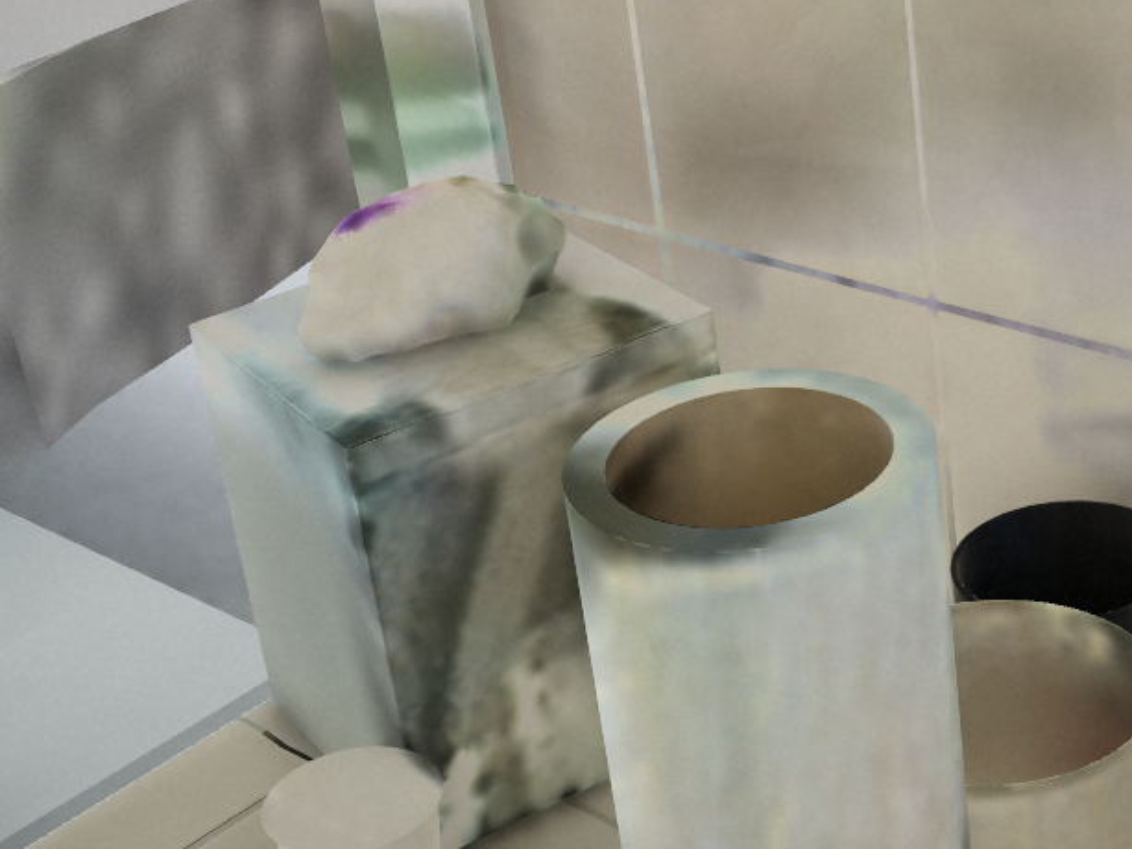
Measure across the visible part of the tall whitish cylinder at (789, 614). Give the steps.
Real size: about 5.2 cm
Opposite edges: (587, 631), (950, 601)
Size in pixels = sqrt((950 - 587)^2 + (631 - 601)^2) = 364 px
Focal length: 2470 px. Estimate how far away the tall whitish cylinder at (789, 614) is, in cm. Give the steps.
Depth = focal length * real size / size in pixels = 2470 * 5.2 / 364 = 35.3 cm
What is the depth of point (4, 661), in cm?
174.6
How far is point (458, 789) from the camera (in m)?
0.712
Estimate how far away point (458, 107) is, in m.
0.830
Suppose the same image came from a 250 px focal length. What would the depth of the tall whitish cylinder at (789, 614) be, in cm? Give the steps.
Depth = focal length * real size / size in pixels = 250 * 5.2 / 364 = 3.6 cm
